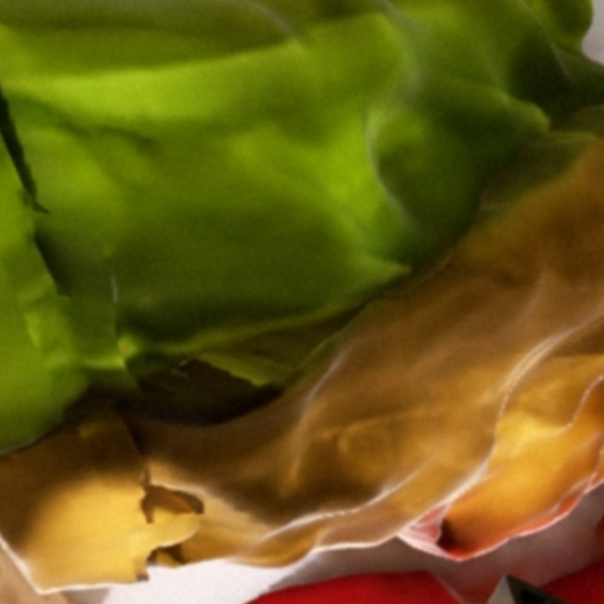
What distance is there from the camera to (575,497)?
198 mm

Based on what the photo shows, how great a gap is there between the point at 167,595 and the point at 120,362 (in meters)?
0.229

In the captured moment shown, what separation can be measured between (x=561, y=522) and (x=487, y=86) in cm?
21.1

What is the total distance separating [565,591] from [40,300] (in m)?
0.276

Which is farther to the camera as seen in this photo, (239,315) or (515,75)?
(515,75)

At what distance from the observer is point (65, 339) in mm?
88

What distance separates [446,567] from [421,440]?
0.613ft

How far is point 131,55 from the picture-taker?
0.071 meters

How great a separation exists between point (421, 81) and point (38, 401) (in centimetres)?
7.5

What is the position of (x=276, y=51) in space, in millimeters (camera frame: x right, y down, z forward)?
(-3, -30, 77)

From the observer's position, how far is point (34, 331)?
8.5cm

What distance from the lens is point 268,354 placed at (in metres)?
0.087

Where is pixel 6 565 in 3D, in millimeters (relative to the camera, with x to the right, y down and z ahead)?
(-126, 114, 259)

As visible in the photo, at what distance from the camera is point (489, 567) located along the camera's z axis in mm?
275

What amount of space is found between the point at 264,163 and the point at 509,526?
0.165 meters

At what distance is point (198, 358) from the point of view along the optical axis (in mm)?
93

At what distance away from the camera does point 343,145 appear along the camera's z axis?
0.284ft

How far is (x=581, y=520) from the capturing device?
26.1 centimetres

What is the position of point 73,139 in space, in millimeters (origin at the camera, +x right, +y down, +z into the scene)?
(-25, -19, 72)
